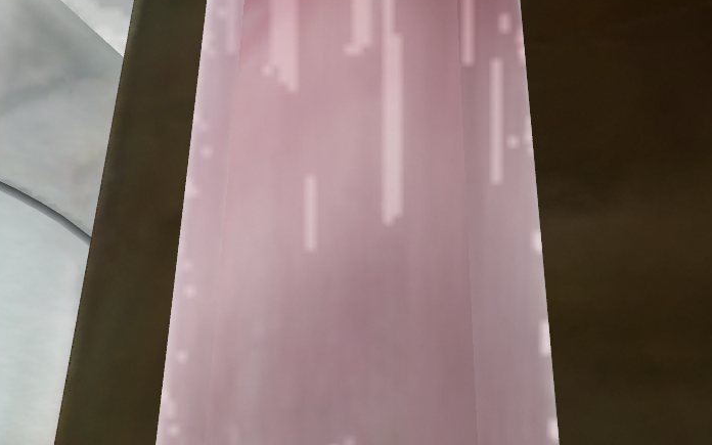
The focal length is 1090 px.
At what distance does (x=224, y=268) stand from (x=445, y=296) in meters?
0.021

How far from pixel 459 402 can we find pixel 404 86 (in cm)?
3.4

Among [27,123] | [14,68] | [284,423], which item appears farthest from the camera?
[27,123]

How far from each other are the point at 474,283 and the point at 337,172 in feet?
0.055

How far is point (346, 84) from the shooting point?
0.110 meters

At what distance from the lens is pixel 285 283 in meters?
0.099

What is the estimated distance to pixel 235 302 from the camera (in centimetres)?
10.0

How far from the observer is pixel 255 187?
0.107 meters

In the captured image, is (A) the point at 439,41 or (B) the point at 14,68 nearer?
(A) the point at 439,41

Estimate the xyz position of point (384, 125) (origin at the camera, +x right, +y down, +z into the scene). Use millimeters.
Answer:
(3, -10, 107)

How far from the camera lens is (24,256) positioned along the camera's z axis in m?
1.544

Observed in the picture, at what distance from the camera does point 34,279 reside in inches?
62.98

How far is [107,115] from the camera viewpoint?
50.17 inches

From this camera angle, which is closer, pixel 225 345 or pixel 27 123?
pixel 225 345

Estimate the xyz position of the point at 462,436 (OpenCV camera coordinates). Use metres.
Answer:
(0.009, 0.018, 0.092)

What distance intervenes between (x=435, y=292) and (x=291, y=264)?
1.3 cm

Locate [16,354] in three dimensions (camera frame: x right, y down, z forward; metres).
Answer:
(-0.566, 0.220, 1.809)

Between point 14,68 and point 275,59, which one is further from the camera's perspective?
point 14,68

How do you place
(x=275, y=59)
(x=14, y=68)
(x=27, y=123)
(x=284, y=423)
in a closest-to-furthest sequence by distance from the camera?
(x=284, y=423) < (x=275, y=59) < (x=14, y=68) < (x=27, y=123)

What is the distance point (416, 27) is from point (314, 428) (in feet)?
0.152

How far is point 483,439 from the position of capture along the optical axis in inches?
3.64

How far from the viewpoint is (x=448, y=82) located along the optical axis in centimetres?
11.3
